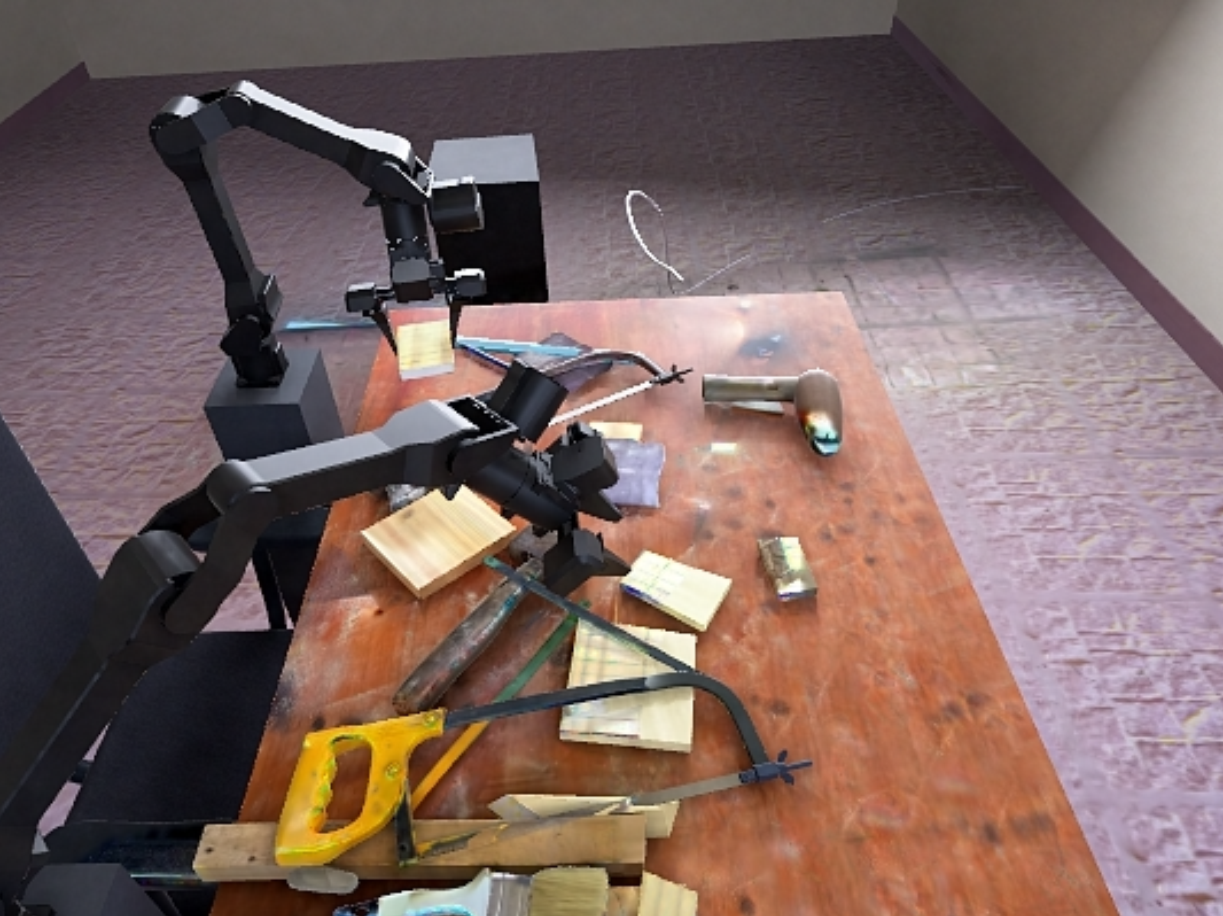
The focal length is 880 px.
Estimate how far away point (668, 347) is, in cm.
132.2
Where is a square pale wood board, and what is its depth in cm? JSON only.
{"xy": [416, 552], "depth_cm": 100.4}
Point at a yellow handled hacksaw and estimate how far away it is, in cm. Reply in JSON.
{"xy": [391, 754], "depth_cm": 78.3}
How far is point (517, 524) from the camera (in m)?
1.057
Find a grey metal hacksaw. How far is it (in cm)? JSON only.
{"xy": [666, 377], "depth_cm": 122.3}
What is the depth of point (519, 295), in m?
2.331
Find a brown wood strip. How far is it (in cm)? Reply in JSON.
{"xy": [618, 843], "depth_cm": 73.3}
